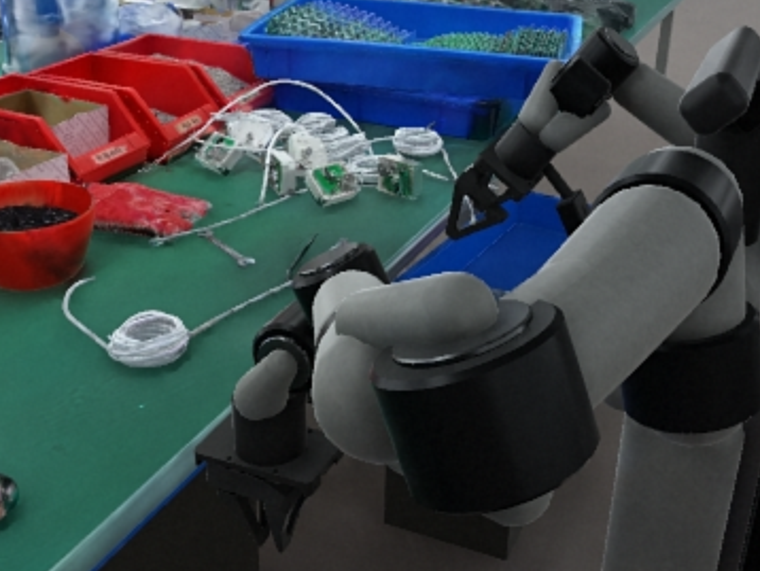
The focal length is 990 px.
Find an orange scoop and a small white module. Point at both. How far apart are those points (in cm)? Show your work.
Orange scoop: at (30, 272), depth ≈ 109.4 cm
Small white module: at (330, 179), depth ≈ 140.3 cm
Gap in the image plane ≈ 31.7 cm
Depth gap = 140.3 - 109.4 = 30.9 cm
Straight-line distance = sqrt(gap in the image plane^2 + depth gap^2) = sqrt(31.7^2 + 30.9^2) = 44.3 cm
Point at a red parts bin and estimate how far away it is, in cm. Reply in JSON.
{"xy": [196, 105], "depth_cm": 160.7}
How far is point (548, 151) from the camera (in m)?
1.047
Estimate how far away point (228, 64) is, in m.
1.750
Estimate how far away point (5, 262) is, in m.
1.078
